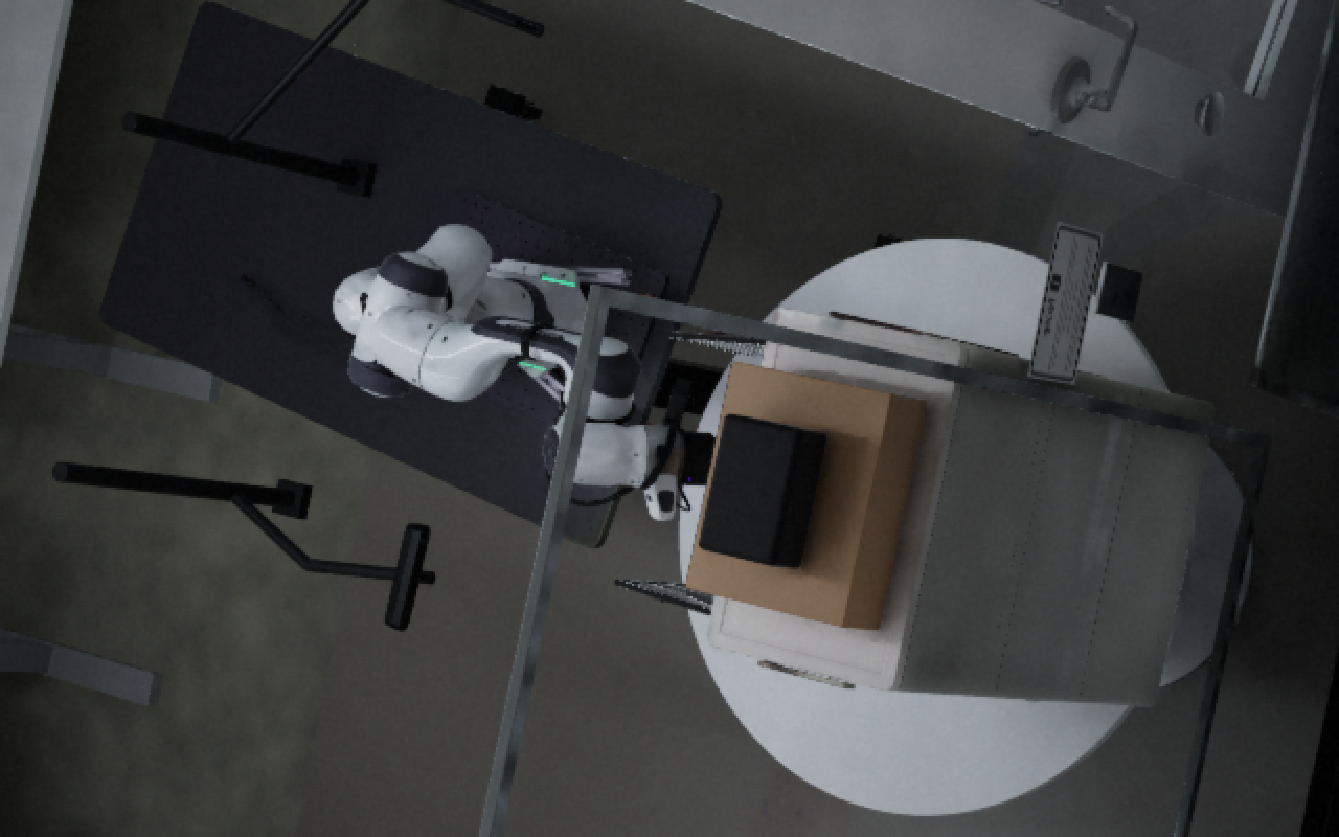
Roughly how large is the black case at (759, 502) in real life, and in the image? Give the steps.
Physical size ≈ 18.1 cm
Edge pixels: (748, 560), (776, 423)
Size in the image = sqrt((776 - 748)^2 + (560 - 423)^2) = 140 px
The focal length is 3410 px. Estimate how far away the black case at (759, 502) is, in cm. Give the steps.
Distance from the camera = focal length * physical size / size in the image = 3410 * 18.1 / 140 = 440.9 cm
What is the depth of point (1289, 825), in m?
5.793
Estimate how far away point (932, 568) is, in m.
4.485
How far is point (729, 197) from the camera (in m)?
6.514
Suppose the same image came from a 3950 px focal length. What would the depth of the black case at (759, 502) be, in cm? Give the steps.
Distance from the camera = focal length * physical size / size in the image = 3950 * 18.1 / 140 = 510.7 cm
